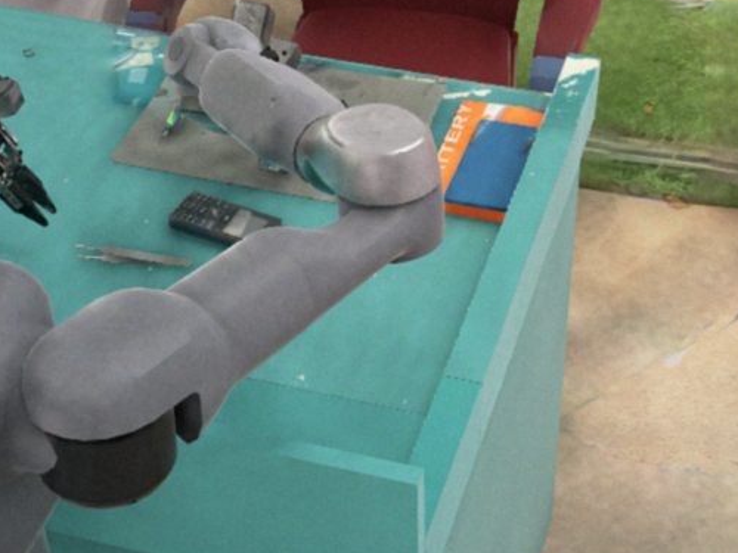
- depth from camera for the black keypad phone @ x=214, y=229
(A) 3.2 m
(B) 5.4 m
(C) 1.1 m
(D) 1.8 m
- D
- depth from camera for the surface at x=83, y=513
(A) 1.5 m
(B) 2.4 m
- A
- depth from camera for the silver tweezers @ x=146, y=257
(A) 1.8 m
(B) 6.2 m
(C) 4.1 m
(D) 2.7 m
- A
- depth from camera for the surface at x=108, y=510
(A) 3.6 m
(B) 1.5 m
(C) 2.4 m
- B
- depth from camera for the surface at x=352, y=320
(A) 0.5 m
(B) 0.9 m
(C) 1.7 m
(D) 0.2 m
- C
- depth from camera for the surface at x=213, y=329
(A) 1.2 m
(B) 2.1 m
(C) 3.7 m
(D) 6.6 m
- A
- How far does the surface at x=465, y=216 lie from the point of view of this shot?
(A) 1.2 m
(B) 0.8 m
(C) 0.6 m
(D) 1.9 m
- D
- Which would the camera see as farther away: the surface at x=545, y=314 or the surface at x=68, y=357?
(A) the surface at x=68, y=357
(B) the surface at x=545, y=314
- B
